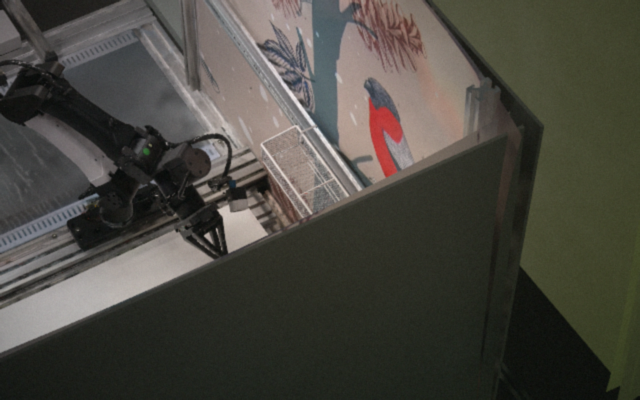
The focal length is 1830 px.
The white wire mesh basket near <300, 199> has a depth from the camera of 3.23 m.
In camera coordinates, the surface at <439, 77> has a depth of 2.77 m.
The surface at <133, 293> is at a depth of 3.54 m.
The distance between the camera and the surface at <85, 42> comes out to 3.97 m.
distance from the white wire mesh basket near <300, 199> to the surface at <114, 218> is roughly 0.52 m
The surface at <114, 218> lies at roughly 3.59 m from the camera.
